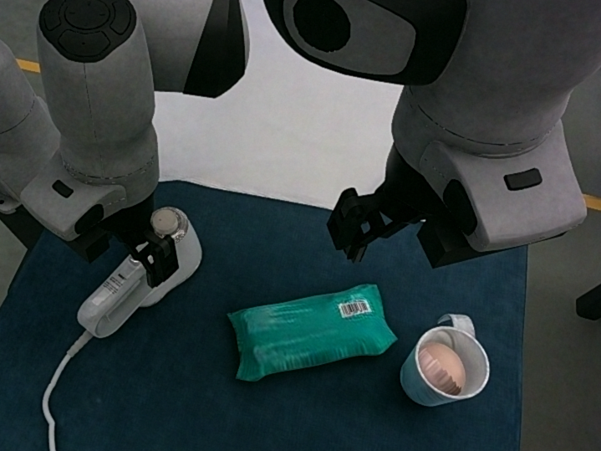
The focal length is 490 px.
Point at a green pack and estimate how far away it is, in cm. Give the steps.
Pixel: (363, 319)
Edges: (238, 347), (384, 317)
Size in the image = sqrt((384 - 238)^2 + (347 - 317)^2) = 149 px
Physical size ≈ 19.3 cm
Distance from the camera = focal length * physical size / size in the image = 490 * 19.3 / 149 = 63.5 cm
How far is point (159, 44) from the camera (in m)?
0.431
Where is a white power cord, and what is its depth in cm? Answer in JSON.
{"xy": [52, 427], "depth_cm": 59.1}
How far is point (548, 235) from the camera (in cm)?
27.9
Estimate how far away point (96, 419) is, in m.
0.615
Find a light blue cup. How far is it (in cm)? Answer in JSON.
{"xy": [470, 351], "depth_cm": 56.1}
